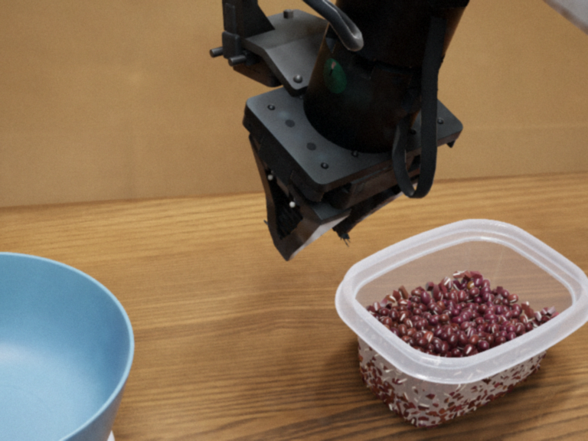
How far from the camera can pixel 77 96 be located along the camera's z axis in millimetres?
773

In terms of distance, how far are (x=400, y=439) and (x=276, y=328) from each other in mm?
127

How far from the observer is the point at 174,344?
695 mm

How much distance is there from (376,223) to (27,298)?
32.8 centimetres

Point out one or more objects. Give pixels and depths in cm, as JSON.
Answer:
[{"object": "clear plastic container", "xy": [379, 276], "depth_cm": 67.3}]

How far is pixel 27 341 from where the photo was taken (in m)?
0.608

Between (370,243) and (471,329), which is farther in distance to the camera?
(370,243)

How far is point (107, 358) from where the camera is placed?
57.4cm

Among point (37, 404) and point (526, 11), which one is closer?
point (37, 404)

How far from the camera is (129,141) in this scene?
31.74 inches

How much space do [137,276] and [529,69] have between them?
14.59 inches

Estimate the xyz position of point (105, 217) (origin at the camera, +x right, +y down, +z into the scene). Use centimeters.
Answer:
(-15.0, -0.2, 81.1)

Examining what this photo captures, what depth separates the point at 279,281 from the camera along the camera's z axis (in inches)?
30.00

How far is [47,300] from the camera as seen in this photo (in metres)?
0.597

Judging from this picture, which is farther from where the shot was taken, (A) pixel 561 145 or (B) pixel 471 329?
(A) pixel 561 145

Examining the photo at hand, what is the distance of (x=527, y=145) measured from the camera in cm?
90.3

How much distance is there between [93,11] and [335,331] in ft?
0.949

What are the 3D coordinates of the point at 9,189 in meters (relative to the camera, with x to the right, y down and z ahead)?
(-0.225, -0.024, 0.806)
